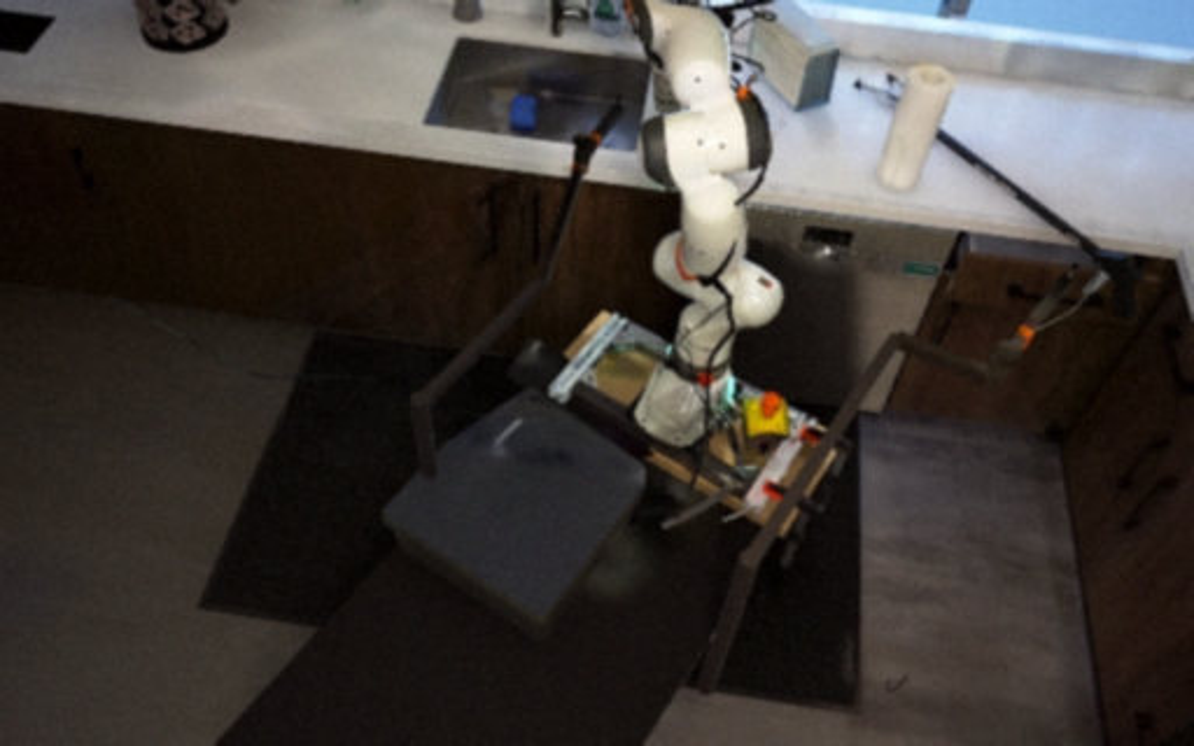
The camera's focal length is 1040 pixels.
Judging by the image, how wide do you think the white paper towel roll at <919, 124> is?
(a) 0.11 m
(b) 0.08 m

a

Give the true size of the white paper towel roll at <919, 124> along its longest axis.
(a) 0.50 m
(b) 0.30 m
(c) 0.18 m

b

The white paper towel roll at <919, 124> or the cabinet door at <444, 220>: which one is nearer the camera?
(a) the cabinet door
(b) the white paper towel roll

b

